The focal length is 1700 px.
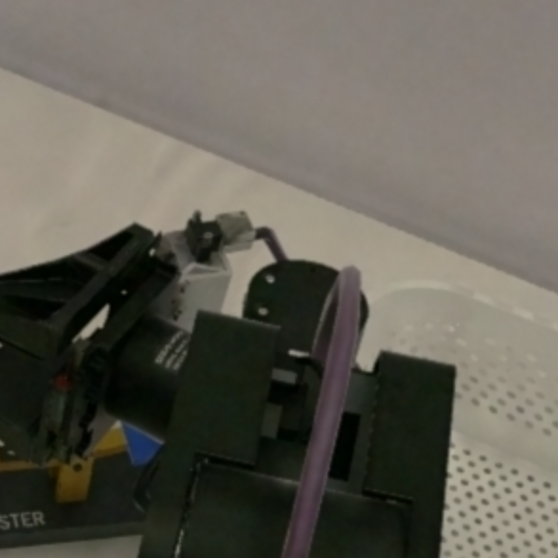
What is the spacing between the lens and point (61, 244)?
122.0 cm

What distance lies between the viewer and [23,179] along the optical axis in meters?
1.266

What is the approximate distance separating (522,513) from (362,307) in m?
0.373

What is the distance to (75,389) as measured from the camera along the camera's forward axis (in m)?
0.804

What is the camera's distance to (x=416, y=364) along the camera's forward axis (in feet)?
1.863

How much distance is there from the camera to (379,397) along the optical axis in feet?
1.817

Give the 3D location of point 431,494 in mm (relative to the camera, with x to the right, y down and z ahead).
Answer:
(48, 67, 527)

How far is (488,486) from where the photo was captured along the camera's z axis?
1113 millimetres

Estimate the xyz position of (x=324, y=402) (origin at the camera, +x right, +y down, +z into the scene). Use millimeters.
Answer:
(13, 35, 475)

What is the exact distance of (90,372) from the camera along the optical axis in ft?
2.661

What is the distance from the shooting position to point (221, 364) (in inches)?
21.71

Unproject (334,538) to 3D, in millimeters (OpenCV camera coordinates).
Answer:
(17, 78, 507)

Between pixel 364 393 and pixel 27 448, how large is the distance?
0.305 metres

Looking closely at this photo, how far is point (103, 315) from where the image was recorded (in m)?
1.173
